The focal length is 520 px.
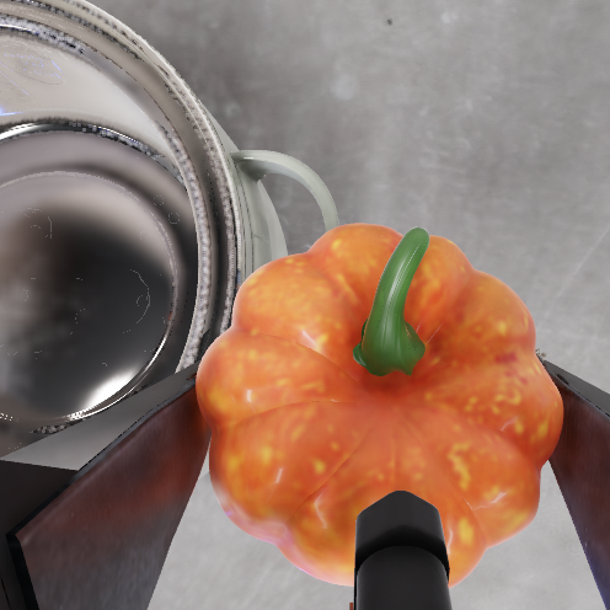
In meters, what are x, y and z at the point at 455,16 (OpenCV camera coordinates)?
(0.102, -0.194, 0.329)

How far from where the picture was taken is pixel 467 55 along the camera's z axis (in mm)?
326

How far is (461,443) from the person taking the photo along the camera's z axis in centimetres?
9.4

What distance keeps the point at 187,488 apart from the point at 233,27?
0.319 m

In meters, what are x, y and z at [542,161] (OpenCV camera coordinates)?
(0.155, -0.093, 0.316)

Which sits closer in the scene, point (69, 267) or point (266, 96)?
point (69, 267)

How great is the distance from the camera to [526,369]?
9.9 cm

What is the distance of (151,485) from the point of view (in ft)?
0.333

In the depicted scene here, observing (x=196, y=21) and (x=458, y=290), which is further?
(x=196, y=21)

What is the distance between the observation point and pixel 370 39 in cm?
33.3

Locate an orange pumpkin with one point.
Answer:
(363, 310)

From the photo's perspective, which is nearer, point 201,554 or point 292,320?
point 292,320

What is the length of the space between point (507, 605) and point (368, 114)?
31.0cm

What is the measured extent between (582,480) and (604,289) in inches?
9.80

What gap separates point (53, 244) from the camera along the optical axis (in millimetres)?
289

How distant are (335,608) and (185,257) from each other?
0.714ft

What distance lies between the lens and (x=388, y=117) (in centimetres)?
32.8

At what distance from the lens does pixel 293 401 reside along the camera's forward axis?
0.097 metres
